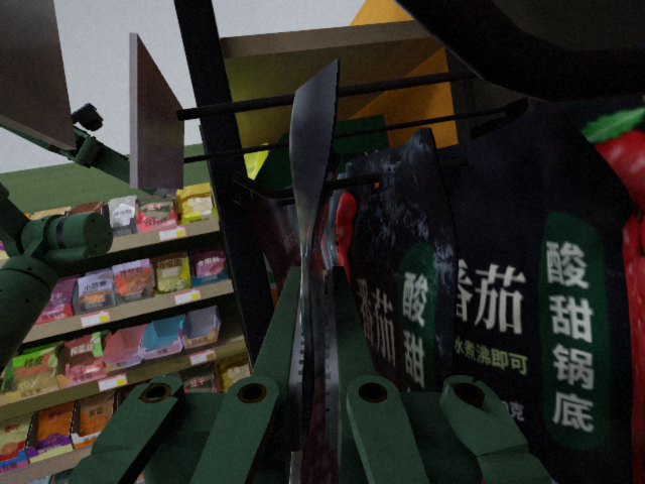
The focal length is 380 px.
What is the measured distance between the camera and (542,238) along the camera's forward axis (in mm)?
156

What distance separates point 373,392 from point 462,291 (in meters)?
0.129

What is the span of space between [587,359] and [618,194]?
2.59 inches

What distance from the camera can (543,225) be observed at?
15.6cm

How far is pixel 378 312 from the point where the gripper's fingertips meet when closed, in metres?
0.031

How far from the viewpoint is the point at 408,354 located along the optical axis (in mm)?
136

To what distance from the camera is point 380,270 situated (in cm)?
16.4

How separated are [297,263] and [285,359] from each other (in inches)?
8.91

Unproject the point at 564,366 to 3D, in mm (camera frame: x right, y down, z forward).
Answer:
(99, 51, 156)

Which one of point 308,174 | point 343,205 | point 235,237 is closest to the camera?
point 308,174

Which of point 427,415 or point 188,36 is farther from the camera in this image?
point 188,36

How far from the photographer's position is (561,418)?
158 mm

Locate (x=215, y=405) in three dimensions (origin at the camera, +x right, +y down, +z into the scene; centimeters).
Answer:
(-2.3, 3.5, 8.2)

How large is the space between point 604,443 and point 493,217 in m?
0.100

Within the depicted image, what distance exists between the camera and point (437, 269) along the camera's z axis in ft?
0.383

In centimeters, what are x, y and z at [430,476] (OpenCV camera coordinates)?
(2.3, 4.9, 8.0)

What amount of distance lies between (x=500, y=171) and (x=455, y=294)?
98mm

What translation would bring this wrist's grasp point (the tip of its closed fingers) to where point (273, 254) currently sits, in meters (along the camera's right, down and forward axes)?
(-0.032, -0.013, 0.110)

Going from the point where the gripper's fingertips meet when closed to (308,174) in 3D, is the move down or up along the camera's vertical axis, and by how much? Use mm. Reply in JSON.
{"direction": "up", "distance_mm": 41}

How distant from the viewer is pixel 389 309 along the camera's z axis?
15.3cm

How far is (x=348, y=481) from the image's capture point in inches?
3.19

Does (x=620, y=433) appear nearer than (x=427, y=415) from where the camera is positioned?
No

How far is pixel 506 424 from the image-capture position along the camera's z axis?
0.072 meters

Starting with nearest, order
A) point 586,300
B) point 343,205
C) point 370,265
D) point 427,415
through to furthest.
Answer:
point 427,415 → point 586,300 → point 370,265 → point 343,205

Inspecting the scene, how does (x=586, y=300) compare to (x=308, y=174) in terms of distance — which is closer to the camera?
(x=308, y=174)

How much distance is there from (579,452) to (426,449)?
120 millimetres

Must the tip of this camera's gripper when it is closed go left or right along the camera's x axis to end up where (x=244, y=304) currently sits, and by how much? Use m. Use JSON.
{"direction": "left", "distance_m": 0.076}
